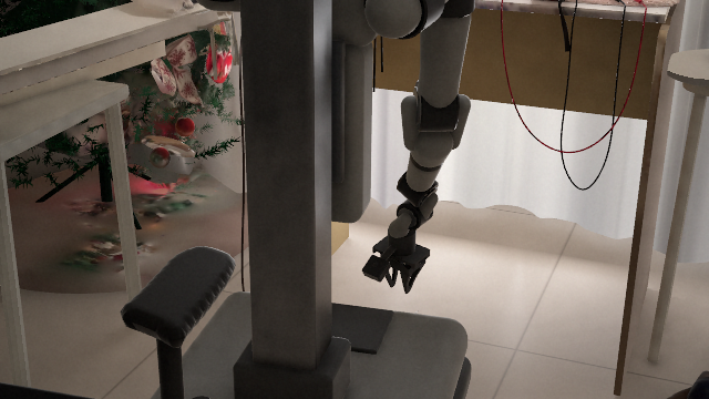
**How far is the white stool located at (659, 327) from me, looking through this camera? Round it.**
7 ft

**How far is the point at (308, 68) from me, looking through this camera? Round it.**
5 ft

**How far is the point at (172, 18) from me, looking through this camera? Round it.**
7 ft

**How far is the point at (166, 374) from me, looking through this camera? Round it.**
3 ft

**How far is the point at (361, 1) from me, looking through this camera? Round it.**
5 ft

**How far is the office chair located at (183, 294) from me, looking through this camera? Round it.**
3 ft

